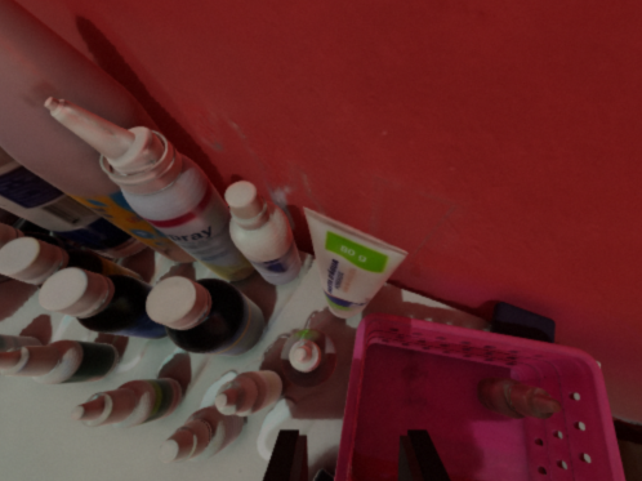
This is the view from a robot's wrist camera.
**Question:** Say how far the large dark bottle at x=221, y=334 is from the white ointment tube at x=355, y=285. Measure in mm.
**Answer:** about 91 mm

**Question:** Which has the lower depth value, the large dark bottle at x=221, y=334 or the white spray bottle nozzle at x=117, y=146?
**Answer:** the white spray bottle nozzle

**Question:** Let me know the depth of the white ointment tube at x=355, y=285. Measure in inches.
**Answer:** about 5.5 in

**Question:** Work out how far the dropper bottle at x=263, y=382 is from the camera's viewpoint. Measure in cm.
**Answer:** about 15.0 cm

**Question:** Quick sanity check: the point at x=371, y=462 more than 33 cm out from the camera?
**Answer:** no

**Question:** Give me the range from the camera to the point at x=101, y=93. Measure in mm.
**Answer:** about 144 mm

